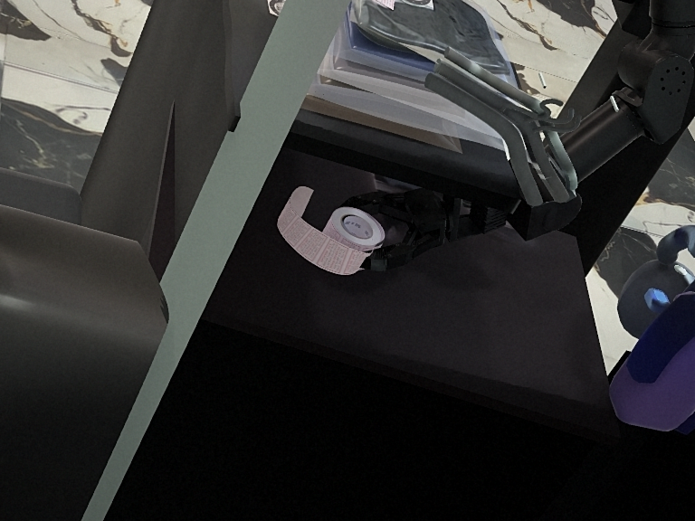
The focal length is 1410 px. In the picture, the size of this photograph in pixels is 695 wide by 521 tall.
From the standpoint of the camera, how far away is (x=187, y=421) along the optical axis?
2.126 metres

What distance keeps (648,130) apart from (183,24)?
0.822 m

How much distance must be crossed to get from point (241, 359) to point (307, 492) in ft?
0.976

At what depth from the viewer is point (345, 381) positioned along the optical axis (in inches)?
81.79

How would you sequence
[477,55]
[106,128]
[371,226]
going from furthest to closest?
[106,128], [371,226], [477,55]

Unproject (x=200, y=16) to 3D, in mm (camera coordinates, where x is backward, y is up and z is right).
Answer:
(-2329, 402, -242)

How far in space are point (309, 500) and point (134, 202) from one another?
24.42 inches

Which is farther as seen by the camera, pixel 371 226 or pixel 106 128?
pixel 106 128

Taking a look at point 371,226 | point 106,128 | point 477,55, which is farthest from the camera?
point 106,128

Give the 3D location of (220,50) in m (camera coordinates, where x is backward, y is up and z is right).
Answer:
(-2.114, 0.314, -0.190)

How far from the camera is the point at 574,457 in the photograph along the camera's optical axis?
2182 millimetres

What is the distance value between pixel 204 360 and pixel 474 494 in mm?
500

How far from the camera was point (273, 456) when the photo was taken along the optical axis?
7.133 ft

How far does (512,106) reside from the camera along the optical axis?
5.906 ft

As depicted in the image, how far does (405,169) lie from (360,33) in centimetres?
18.3

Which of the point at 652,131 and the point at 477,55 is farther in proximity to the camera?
the point at 652,131

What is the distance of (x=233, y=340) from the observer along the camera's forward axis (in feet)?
6.647

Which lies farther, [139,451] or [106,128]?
[106,128]

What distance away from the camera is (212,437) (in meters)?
2.147

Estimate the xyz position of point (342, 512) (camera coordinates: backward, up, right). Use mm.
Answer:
(-2255, -402, -8)

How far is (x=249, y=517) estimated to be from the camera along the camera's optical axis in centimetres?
226.1

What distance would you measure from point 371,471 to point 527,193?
22.19 inches

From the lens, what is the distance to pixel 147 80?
267.2cm
